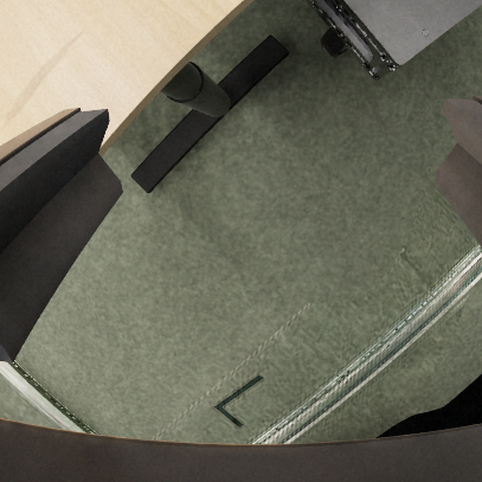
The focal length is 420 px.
How big is the sideways gap from the hand to the point at (37, 68), and which way? Roughly is fine.
=> Relative to the jaws, the side-to-side position of the point at (37, 68) is 7 in to the left.
The point at (111, 55) within 4 in of the fingers' ends?
=> no
remaining fingertip advance to the point at (37, 68)? Roughly is fine.
=> Looking down the gripper's axis, the fingertips are behind the point at (37, 68) by 7 in.
